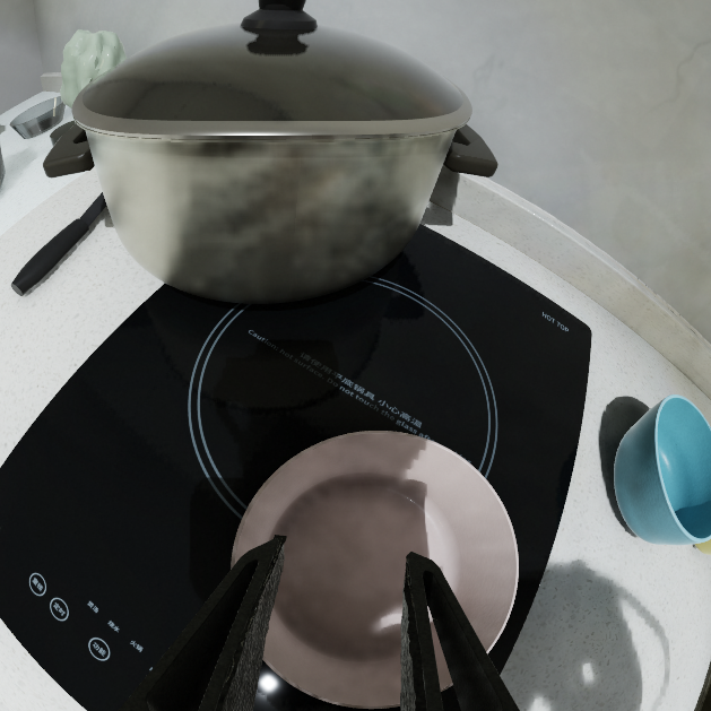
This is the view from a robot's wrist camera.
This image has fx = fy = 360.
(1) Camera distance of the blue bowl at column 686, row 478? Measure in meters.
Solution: 0.196 meters
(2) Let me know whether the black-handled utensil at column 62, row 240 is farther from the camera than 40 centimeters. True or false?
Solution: false
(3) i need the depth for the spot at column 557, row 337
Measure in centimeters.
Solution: 26.5 centimeters
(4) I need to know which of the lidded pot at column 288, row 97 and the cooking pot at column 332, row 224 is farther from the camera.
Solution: the cooking pot
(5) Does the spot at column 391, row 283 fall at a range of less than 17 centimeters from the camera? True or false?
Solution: false
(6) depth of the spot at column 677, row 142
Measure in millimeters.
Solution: 169 millimeters
